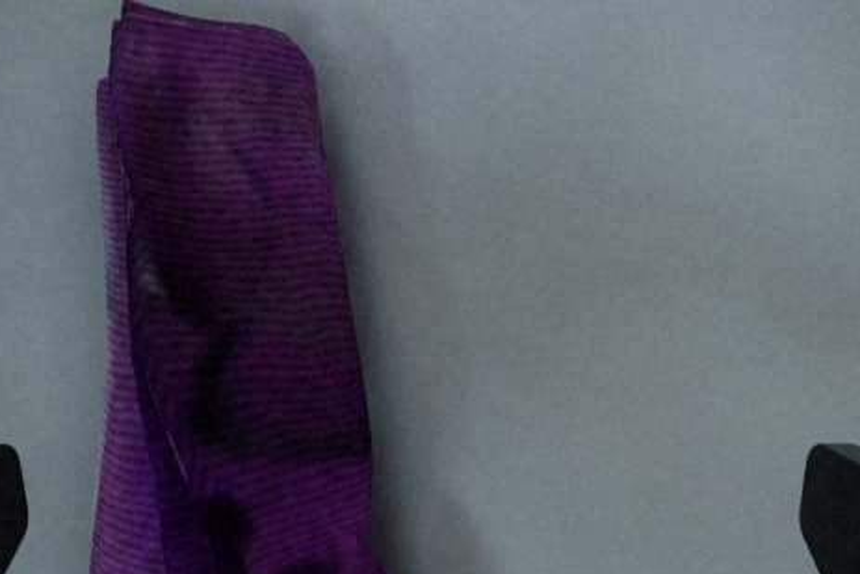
- how far to the purple cloth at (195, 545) from gripper tips in each direction
- Looks like 3.7cm to the left, 2.8cm down and 3.5cm forward.
- how far to the spot at (338, 552) from gripper tips in each direction
- Looks like 1.4cm to the left, 3.1cm down and 3.8cm forward.
- how far to the spot at (612, 242) from gripper tips in each direction
- Looks like 3.8cm to the right, 1.3cm up and 8.4cm forward.
- Quick sanity check: is the spot at (461, 359) closer than 4cm to the end effector tips? Write 1 for yes and 0 for no.
- 0
